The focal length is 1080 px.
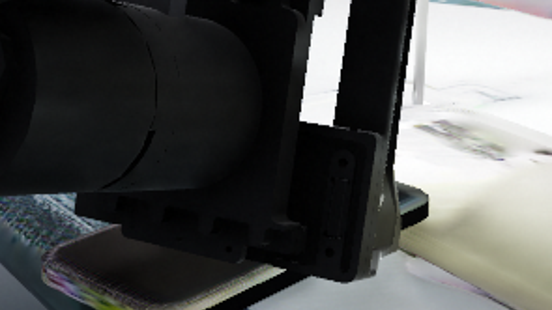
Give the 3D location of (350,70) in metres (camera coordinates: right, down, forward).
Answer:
(0.025, -0.028, 0.359)

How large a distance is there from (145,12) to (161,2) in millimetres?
14

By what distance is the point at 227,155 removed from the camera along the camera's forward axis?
343 millimetres

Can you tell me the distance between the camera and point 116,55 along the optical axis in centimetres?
28.9

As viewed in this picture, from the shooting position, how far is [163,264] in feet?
1.43

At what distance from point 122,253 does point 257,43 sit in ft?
0.44

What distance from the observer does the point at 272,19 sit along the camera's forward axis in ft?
1.14

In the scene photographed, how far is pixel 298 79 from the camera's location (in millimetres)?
349

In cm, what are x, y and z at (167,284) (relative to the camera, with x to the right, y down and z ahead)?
(-4.1, 5.0, 41.8)

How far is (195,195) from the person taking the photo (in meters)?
0.36

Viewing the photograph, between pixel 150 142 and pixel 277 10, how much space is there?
0.228 ft

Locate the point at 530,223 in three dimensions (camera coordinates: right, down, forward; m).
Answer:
(0.119, 0.032, 0.499)

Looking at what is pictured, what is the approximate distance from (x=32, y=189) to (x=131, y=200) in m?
0.10

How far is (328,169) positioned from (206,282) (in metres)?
0.09

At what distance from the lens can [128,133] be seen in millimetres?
294

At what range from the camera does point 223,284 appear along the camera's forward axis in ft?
1.37

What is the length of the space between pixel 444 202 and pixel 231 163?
0.20 meters

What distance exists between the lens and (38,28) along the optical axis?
26.5 cm
